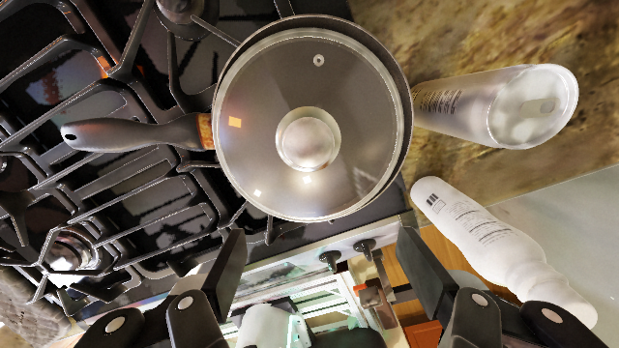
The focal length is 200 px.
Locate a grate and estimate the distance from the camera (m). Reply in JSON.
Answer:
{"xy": [84, 193], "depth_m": 0.323}

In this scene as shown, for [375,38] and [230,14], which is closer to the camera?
[375,38]

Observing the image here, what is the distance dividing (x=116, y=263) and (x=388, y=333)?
685 mm

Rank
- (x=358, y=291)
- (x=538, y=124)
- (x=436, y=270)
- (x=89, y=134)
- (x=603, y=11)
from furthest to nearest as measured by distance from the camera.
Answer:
(x=358, y=291)
(x=603, y=11)
(x=89, y=134)
(x=538, y=124)
(x=436, y=270)

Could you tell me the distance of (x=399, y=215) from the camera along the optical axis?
333 millimetres

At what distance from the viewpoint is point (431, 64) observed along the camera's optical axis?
25.9 cm

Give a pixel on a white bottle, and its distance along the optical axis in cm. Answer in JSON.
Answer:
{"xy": [455, 212], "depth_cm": 22.3}

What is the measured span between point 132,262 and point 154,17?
14.36 inches

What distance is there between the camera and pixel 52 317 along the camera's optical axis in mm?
449

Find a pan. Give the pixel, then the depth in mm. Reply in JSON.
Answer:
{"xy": [139, 134], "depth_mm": 201}

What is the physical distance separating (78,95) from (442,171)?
0.492 metres

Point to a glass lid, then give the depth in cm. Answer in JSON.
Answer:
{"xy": [314, 102], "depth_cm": 17.9}

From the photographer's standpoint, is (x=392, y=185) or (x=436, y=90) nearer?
(x=436, y=90)

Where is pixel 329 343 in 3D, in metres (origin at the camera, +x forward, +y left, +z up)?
(0.519, -0.051, -0.438)

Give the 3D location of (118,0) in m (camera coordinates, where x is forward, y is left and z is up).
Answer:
(0.250, 0.238, 0.216)

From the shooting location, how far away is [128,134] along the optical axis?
7.87 inches

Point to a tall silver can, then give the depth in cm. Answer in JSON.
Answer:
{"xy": [543, 110], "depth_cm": 13.6}

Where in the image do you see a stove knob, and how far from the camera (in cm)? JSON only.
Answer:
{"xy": [337, 254], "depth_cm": 38.5}

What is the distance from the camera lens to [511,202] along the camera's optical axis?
566 millimetres

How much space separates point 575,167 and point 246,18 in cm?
50.6

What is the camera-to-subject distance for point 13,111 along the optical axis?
1.005 ft

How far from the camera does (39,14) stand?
26.0 cm

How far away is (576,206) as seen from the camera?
1.296ft
